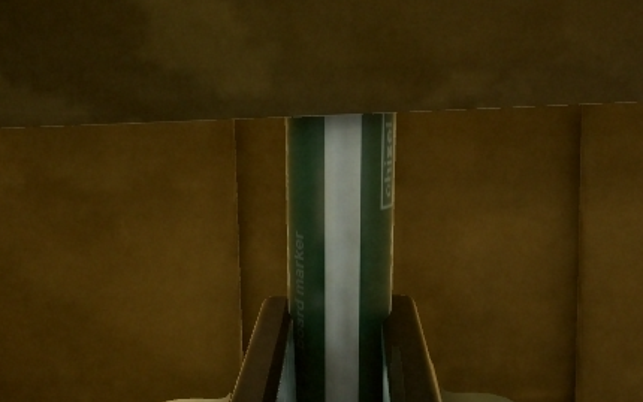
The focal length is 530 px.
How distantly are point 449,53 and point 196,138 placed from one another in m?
0.123

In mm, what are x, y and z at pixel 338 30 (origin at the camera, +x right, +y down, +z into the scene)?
(2, -19, 59)

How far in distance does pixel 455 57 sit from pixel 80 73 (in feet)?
0.149

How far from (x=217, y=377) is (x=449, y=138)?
111mm

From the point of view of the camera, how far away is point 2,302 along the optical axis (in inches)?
7.04

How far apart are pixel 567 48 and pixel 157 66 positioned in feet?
0.161

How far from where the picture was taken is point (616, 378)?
17.5cm

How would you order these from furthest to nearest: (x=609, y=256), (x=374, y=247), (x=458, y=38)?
1. (x=609, y=256)
2. (x=374, y=247)
3. (x=458, y=38)

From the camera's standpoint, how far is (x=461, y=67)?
0.066 m

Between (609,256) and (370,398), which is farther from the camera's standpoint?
(609,256)

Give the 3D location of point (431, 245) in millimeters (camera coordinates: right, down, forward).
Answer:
(37, 15, 177)

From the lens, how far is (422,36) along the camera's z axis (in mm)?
60

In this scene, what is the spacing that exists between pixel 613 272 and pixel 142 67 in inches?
6.48

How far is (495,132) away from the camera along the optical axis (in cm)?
17.3

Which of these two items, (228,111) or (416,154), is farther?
(416,154)

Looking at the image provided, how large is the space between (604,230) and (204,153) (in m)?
0.133

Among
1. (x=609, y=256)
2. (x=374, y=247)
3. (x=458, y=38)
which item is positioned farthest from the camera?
(x=609, y=256)

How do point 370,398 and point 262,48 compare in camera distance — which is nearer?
point 262,48

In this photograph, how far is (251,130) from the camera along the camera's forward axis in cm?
17.5

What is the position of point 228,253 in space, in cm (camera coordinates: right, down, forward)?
(-3.1, 1.7, 17.5)

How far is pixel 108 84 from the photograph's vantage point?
67 millimetres

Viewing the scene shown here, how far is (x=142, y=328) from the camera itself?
0.585 ft

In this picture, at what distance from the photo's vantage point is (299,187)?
0.082 metres
